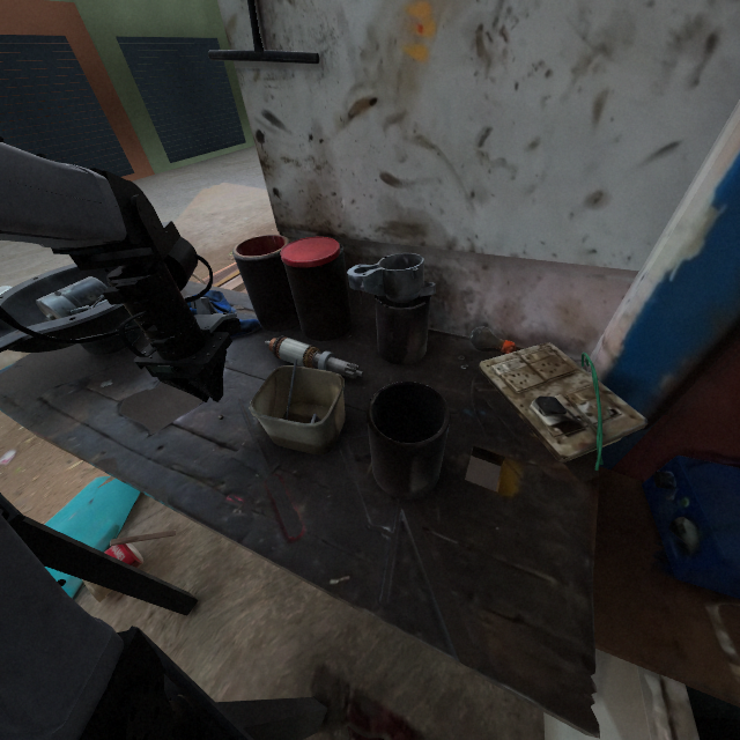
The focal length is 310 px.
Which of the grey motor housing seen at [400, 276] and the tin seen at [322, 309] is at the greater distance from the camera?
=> Farther: the tin
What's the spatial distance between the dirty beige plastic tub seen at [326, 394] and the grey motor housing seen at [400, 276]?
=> approx 21.9 cm
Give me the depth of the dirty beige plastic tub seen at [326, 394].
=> Around 50.0 cm.
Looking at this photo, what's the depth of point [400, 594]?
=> I'd estimate 33.4 cm.
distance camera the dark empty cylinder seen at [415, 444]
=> 32.0 cm or so.
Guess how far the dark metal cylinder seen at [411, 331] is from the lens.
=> Approximately 53.2 cm.
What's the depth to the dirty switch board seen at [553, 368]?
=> Estimated at 48.2 cm.
